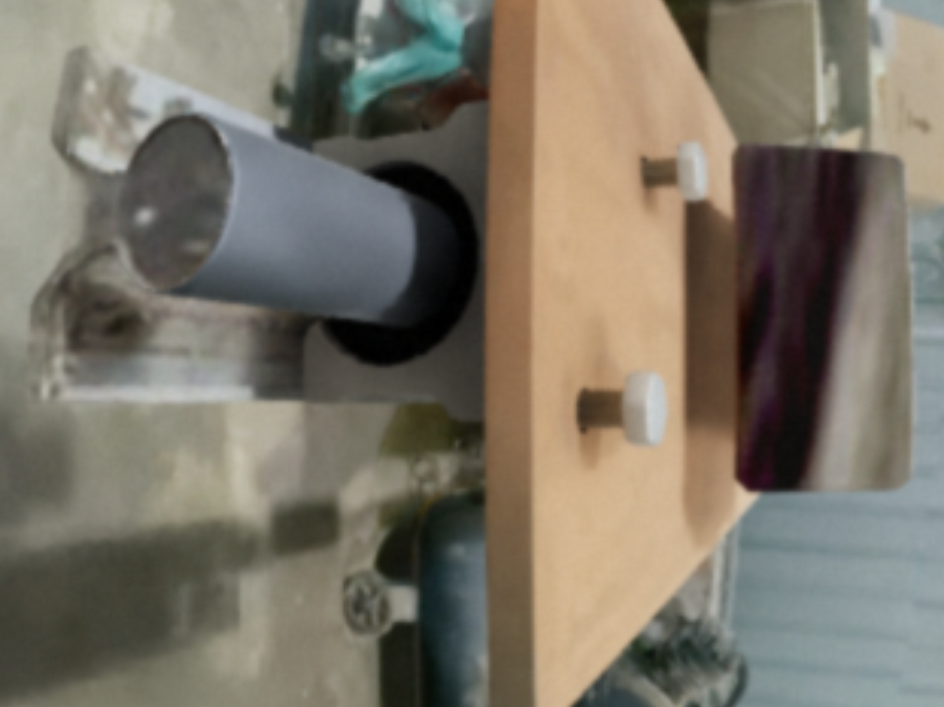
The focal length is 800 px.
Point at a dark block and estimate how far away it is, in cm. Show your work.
Pixel: (796, 283)
Edges: (822, 149), (822, 490)
Size in pixels = 490 - 149 = 341 px
True size ≈ 7.8 cm
Distance from the camera = focal length × true size / size in pixels = 800 × 7.8 / 341 = 18.3 cm
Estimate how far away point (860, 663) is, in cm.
161.7
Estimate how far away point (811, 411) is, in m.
0.17
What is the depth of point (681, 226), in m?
0.18
